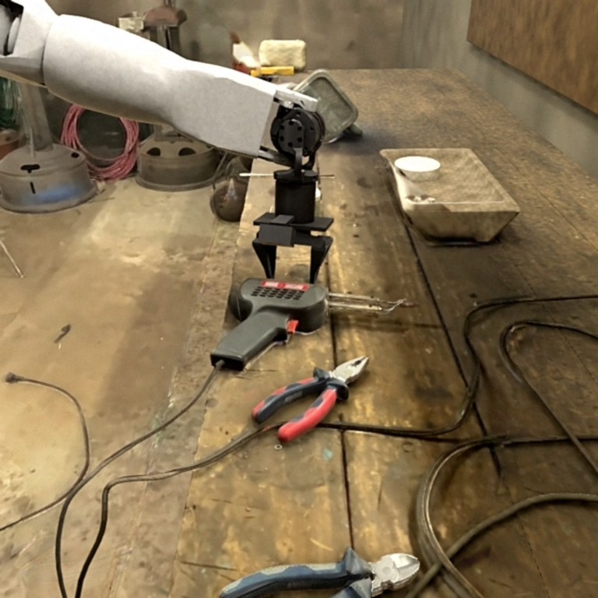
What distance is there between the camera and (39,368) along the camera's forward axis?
2095 mm

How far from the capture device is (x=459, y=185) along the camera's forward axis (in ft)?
3.597

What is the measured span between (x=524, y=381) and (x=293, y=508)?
12.73 inches

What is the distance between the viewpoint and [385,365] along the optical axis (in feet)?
2.294

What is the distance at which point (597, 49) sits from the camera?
4.013 feet

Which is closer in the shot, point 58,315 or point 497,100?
point 497,100

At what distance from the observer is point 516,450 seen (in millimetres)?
580

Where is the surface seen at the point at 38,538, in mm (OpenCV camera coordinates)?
(-685, 630, 1491)

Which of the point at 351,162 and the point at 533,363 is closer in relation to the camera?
the point at 533,363

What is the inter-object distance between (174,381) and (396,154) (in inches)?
47.24

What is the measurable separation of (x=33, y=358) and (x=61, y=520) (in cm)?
173.3

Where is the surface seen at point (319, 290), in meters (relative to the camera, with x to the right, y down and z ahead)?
(0.027, -0.012, 0.754)

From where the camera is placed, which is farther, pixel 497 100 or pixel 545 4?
pixel 497 100

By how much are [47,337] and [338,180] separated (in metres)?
1.543

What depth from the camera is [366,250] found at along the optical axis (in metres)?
0.963

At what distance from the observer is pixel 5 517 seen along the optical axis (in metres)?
1.548

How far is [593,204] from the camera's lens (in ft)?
3.670
